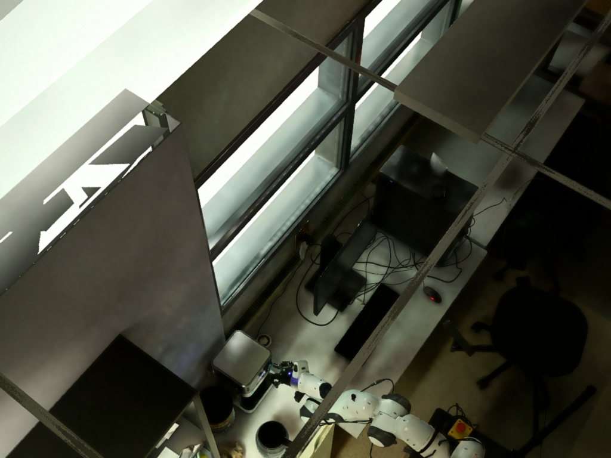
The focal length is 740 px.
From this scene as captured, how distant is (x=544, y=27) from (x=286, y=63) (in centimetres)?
87.3

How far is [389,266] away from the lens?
3.936m

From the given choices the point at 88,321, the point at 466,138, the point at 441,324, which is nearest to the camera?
the point at 466,138

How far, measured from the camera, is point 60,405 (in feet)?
7.294

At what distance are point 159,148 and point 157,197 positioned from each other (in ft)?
0.605

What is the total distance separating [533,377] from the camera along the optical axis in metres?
3.081

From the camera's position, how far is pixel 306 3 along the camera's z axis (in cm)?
247.9

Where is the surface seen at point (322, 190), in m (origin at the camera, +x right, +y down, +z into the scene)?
(0.084, -0.191, 3.680)

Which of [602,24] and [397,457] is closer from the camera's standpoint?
[602,24]

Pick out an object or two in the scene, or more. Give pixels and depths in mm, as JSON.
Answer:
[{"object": "computer monitor", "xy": [333, 261], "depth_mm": 3358}]

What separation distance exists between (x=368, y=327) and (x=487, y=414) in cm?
105.5

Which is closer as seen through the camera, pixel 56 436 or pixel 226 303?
pixel 56 436

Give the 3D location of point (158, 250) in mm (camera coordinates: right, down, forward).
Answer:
(-450, 67, 2273)

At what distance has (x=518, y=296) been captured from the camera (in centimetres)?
410.7

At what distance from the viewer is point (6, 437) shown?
2.097 meters

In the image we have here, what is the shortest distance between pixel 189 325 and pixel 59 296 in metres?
0.939

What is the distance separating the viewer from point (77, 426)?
7.193ft

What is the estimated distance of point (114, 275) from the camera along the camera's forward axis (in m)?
2.124
